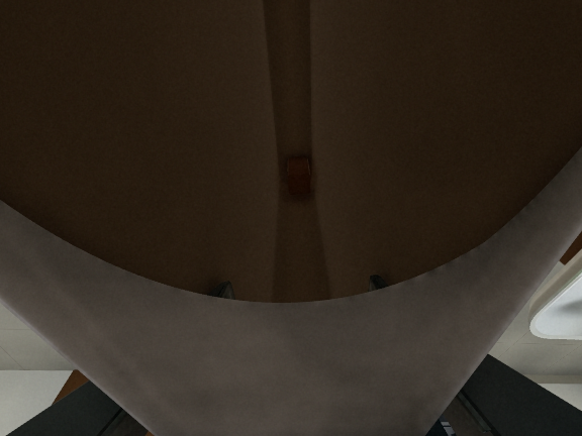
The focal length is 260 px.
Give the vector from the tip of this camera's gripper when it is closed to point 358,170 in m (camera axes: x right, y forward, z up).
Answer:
(0.028, 0.021, 0.050)

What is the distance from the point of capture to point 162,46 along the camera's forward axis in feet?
0.22

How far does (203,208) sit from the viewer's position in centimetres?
8.8

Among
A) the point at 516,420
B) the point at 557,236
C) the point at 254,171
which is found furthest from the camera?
the point at 254,171

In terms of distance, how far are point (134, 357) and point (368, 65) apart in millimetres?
107

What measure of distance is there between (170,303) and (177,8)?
91mm

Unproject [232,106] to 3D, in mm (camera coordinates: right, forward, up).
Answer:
(-30, 138, 59)

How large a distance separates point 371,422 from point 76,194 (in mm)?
50

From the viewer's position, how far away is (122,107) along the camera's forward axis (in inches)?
1.97

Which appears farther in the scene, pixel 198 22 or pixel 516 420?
pixel 198 22

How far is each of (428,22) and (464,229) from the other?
4.3cm

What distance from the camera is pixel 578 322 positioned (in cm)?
33.0

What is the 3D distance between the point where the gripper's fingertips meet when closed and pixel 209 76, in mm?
90

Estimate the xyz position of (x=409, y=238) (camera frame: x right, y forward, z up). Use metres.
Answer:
(0.031, 0.066, -0.005)

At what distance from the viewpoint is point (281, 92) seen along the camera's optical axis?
402 millimetres

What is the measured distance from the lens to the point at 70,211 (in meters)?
0.04

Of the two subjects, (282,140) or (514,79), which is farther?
(282,140)

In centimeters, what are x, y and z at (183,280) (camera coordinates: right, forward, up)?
(-2.8, 7.1, -1.6)

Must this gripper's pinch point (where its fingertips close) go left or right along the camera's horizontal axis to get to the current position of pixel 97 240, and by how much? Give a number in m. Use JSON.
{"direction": "left", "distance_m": 0.033}

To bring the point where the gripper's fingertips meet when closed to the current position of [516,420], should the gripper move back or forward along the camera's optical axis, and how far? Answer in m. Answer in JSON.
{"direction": "back", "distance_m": 0.062}

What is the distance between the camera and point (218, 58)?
0.381 ft

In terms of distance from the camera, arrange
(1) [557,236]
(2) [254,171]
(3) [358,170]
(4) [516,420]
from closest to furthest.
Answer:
(1) [557,236] < (4) [516,420] < (3) [358,170] < (2) [254,171]

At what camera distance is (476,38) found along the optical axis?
0.124 ft

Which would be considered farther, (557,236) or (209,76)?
(209,76)

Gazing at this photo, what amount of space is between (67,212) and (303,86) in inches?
16.30

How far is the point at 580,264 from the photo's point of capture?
0.904 feet

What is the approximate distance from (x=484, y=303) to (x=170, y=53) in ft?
0.28
